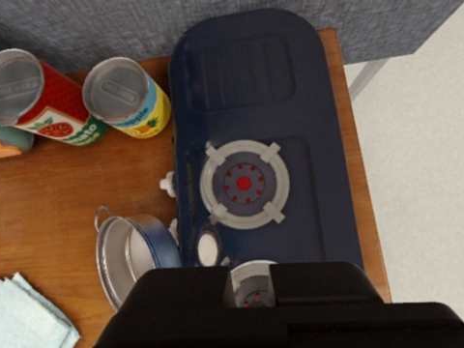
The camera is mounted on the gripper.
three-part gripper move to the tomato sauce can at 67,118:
0.184 m to the left, then 0.109 m up, then 0.113 m forward
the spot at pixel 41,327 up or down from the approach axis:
down
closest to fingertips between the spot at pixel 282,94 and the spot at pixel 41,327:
the spot at pixel 282,94
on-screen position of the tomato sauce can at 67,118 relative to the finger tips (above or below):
above
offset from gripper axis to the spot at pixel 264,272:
0.008 m to the right, then 0.012 m down
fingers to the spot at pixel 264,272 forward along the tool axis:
0.043 m
